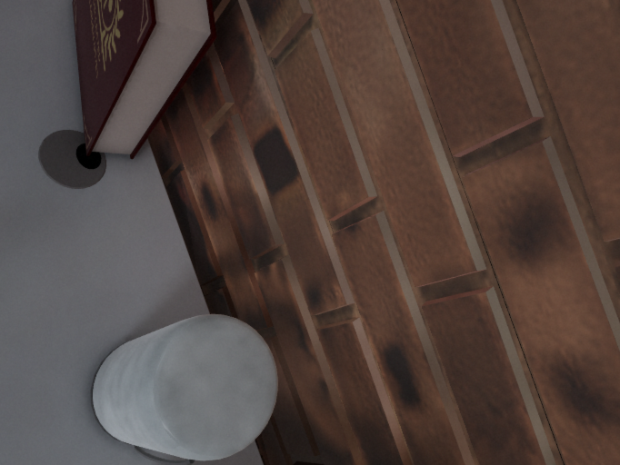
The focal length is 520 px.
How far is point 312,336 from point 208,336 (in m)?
0.118

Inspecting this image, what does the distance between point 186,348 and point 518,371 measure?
0.629 ft

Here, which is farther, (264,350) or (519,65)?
(264,350)

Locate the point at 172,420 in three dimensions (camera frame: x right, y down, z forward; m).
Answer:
(-0.080, 0.109, 0.298)

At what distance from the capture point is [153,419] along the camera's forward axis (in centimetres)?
29.8

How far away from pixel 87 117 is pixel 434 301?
0.356 metres

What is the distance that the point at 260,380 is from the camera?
0.334 metres

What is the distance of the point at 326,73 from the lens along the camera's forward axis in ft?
1.110

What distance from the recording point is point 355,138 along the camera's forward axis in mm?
337

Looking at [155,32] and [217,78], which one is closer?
[155,32]

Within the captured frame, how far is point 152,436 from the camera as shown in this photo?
12.24 inches

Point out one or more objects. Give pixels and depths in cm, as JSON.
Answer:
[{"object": "dark red book", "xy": [130, 91], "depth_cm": 40.5}]

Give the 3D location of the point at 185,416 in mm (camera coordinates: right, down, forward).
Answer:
(-73, 108, 302)

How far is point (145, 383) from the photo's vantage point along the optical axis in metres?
0.304

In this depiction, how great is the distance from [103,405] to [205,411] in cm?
13.3

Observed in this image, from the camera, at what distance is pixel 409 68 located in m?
0.288

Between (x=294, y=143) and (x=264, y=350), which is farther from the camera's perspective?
(x=294, y=143)

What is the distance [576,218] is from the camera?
9.14 inches
